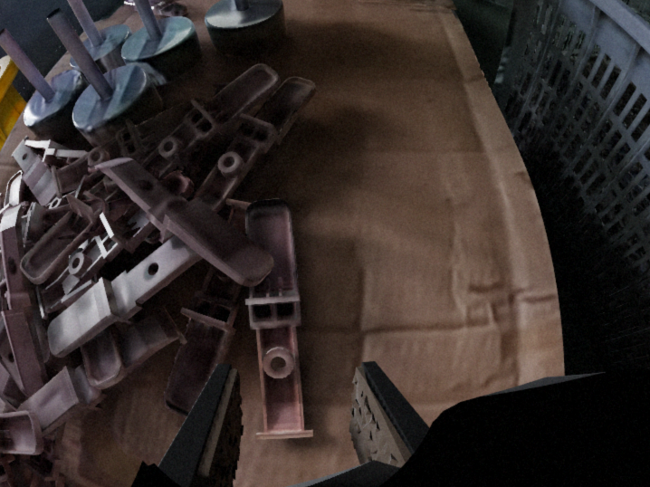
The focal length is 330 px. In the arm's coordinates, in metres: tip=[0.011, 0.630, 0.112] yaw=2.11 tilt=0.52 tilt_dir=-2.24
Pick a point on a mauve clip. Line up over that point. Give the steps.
Mauve clip: pixel (276, 338)
Where the gripper would land: (310, 396)
Offset right in the picture: about -0.013 m
Offset up in the picture: about 0.024 m
Picture right, in the arm's axes = (cos(yaw), sin(yaw)) = (cos(2.11), sin(2.11)) = (-0.513, 0.858)
Picture up, in the arm's axes = (-sin(yaw), cos(yaw)) = (-0.858, -0.513)
Move = offset right * picture right + offset up * picture up = -0.013 * (-0.513, 0.858) + 0.024 * (-0.858, -0.513) = (-0.014, -0.023) m
Goal = tip + move = (0.011, 0.630) + (-0.014, -0.023) = (-0.003, 0.607) m
Length of the move = sqrt((-0.014)^2 + (-0.023)^2) = 0.027 m
Lined up to begin with (within 0.02 m)? 0.027 >= 0.02, so no
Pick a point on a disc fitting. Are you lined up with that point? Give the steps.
Disc fitting: pixel (57, 102)
Where the gripper would land: (310, 396)
Offset right in the picture: about -0.173 m
Offset up in the picture: about 0.173 m
Picture right, in the arm's axes = (cos(yaw), sin(yaw)) = (cos(2.11), sin(2.11)) = (-0.513, 0.858)
Picture up, in the arm's axes = (-sin(yaw), cos(yaw)) = (-0.858, -0.513)
Move = offset right * picture right + offset up * picture up = -0.173 * (-0.513, 0.858) + 0.173 * (-0.858, -0.513) = (-0.060, -0.237) m
Goal = tip + move = (0.011, 0.630) + (-0.060, -0.237) = (-0.049, 0.393) m
Length of the move = sqrt((-0.060)^2 + (-0.237)^2) = 0.244 m
Lined up (within 0.02 m)? 0.244 >= 0.02, so no
